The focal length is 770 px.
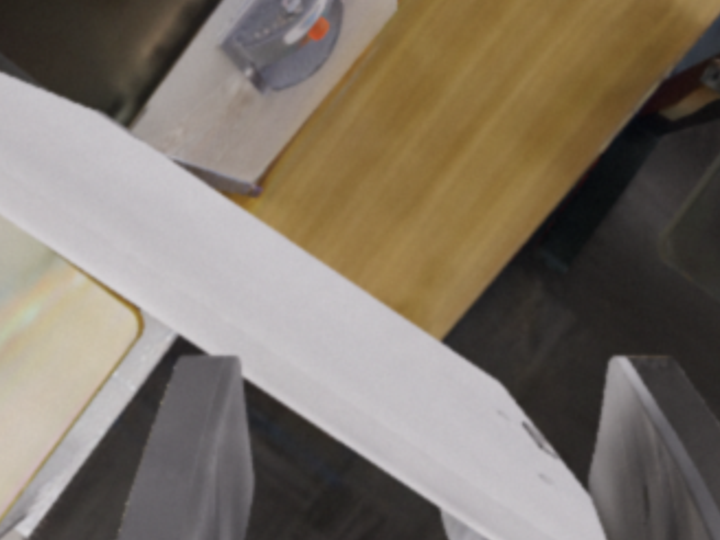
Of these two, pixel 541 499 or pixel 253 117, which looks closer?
pixel 541 499

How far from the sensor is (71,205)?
17.5 centimetres

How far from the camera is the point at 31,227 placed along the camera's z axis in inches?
6.56

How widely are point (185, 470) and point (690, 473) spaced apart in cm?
4.6

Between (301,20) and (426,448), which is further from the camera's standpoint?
(301,20)

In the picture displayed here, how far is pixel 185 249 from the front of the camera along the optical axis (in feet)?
0.697

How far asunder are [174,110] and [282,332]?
36.2 centimetres

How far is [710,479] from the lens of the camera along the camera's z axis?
68 mm

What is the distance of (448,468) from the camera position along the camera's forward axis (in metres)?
0.168

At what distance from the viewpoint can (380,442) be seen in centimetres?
16.8

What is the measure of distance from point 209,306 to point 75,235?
0.033 meters

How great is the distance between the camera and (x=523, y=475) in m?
0.215

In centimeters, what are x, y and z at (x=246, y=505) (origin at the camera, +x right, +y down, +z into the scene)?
(-1.3, 2.8, 9.0)

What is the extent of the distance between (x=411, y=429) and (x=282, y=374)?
0.035m

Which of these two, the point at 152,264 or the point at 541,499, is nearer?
the point at 152,264

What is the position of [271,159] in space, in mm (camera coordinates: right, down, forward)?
(-110, -136, 948)

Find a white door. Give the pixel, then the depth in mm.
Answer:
(475, 466), 185 mm

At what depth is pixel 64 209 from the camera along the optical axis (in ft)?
0.547
